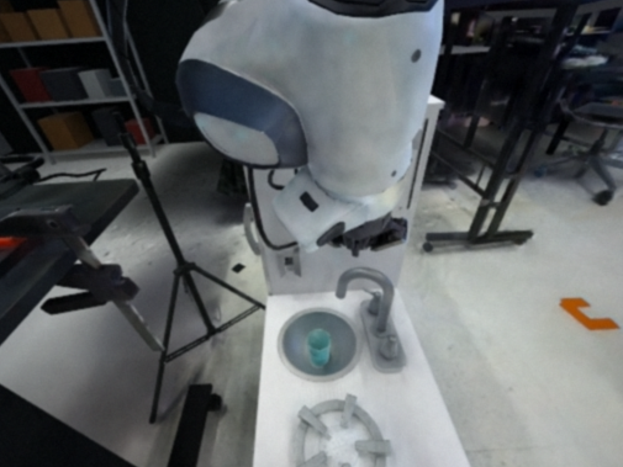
The mint green cup at (318, 353) — depth?
Answer: 51.2 centimeters
At what distance from the camera does the tap spout at (384, 281) appear?
Answer: 44.8 centimeters
depth from camera for the spot at (297, 93)
Answer: 16.5 centimeters
Determine whether the spot at (316, 403) or the metal sink bowl at (292, 343) is closer to the camera.
Answer: The spot at (316, 403)
Depth reading at the spot at (333, 339)?
Answer: 58.4 centimeters
